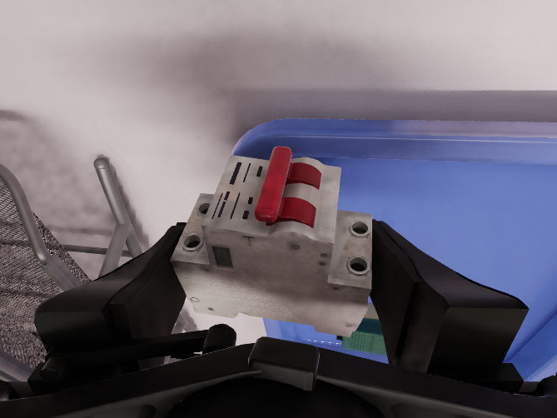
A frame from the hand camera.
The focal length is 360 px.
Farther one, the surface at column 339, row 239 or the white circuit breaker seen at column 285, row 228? surface at column 339, row 239
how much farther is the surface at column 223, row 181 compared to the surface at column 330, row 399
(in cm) 6.2
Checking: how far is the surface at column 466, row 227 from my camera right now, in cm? 24.1
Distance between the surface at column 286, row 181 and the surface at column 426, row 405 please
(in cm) 7.8
